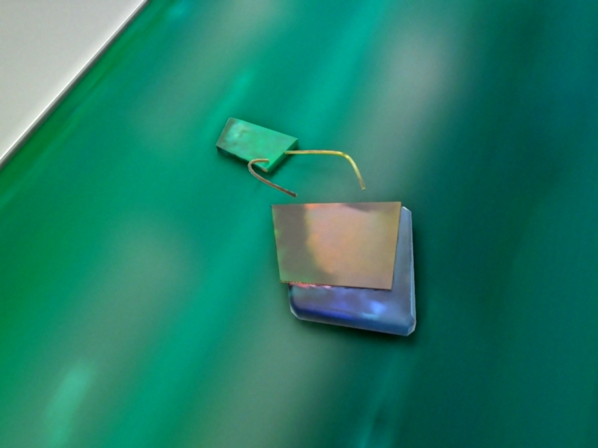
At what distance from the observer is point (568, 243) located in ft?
0.850

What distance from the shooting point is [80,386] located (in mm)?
240

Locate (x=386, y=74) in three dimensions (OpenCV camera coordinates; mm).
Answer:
(48, -83, 327)

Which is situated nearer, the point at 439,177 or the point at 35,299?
the point at 35,299

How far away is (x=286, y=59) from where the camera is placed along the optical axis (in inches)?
13.43

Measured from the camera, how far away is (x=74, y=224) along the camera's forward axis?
28.6cm

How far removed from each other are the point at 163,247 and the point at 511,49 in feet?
0.716

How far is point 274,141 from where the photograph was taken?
0.298 m

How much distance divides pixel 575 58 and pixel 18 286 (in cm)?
30.6

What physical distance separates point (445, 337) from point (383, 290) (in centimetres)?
3.2

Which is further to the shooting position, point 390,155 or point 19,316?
point 390,155

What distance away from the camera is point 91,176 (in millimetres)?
303

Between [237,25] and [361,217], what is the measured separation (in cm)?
17.1

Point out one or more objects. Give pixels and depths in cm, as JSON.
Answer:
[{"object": "battery pack", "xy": [355, 274], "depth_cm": 24.1}]

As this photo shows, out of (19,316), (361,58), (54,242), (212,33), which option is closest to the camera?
(19,316)

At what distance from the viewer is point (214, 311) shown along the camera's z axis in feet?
0.834

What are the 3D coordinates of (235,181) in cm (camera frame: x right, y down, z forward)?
(-3.2, -2.1, 29.3)

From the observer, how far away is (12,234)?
286mm
